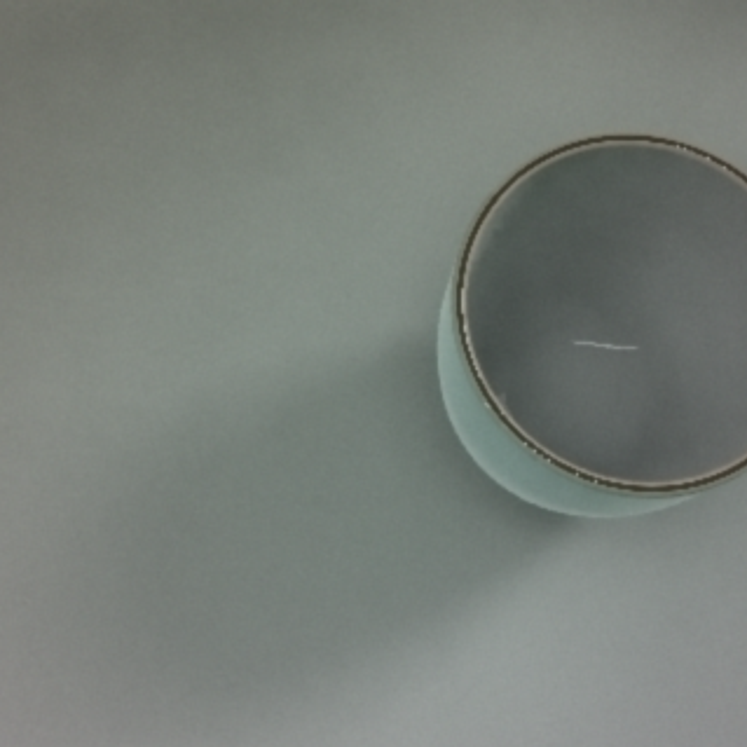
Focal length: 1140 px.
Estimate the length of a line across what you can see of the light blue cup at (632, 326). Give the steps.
Actual span ≈ 7.5 cm
Edges: (632, 134), (632, 514)
Span in the image = 514 - 134 = 380 px
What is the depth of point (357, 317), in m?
0.291
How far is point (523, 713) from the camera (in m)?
0.273
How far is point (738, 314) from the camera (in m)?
0.253
